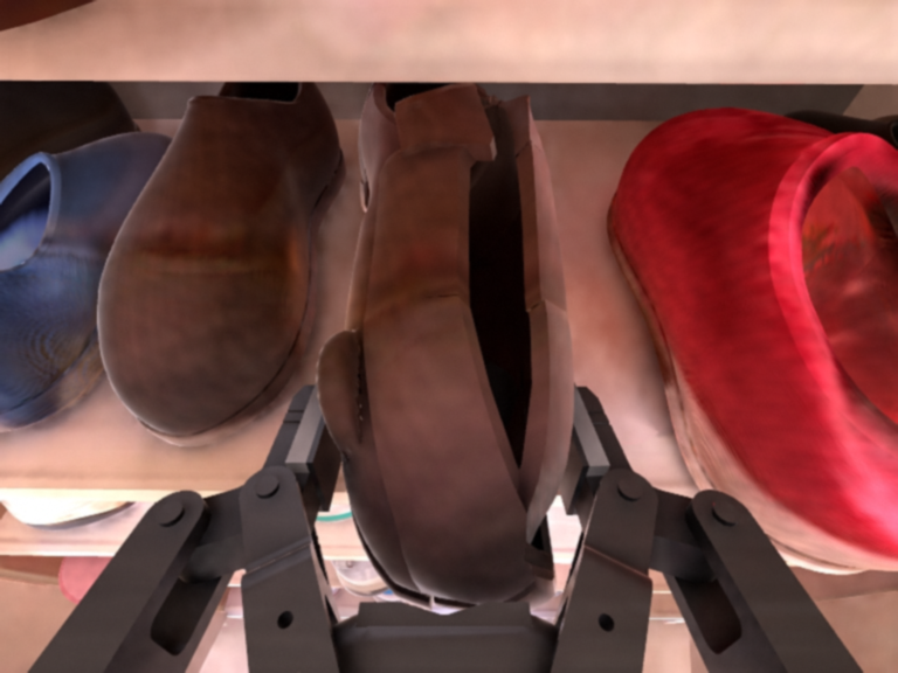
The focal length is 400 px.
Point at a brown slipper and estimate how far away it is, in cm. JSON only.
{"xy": [447, 393], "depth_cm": 9.2}
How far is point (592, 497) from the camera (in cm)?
9.4
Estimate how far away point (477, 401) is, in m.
0.090
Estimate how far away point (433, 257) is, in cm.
11.0
